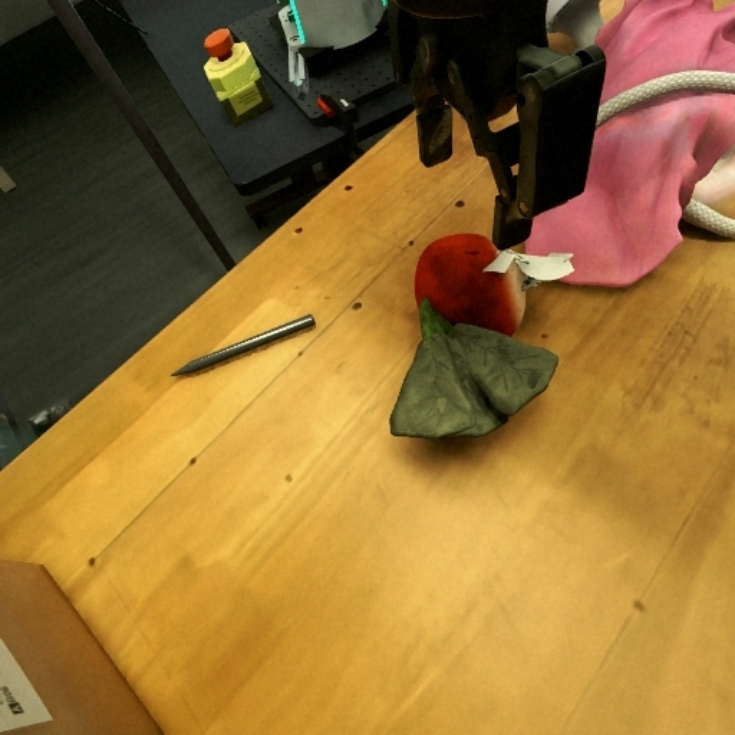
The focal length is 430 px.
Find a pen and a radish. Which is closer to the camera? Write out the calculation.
Pen: pixel (309, 322), depth ~ 40.1 cm
Radish: pixel (478, 305), depth ~ 31.1 cm
Compare the depths: 31.1 < 40.1
Answer: radish
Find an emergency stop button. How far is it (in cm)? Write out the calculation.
Position in the image: (234, 76)
Edge pixels: (212, 86), (255, 64)
Apparent size = sqrt((255 - 212)**2 + (86 - 64)**2) = 48 px
Real size ~ 7.6 cm
Distance from the camera = focal length * real size / apparent size = 430 * 7.6 / 48 = 68.1 cm
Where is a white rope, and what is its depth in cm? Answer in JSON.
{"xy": [652, 89], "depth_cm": 33.7}
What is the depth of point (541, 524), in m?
0.290
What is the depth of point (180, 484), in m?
0.355
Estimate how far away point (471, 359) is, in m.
0.305
